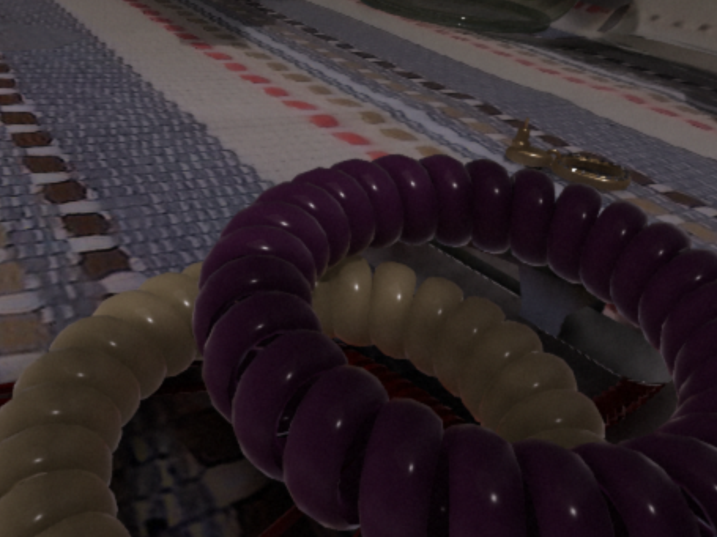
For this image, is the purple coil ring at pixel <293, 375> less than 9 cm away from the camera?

yes

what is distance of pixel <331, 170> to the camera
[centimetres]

7.0 cm

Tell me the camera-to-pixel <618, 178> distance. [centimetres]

15.1 cm

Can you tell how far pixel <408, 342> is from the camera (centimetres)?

6.9 cm

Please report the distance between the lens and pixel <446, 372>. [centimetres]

6.7 cm

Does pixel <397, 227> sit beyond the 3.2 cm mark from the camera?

yes

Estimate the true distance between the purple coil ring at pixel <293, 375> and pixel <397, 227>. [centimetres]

3.3 cm

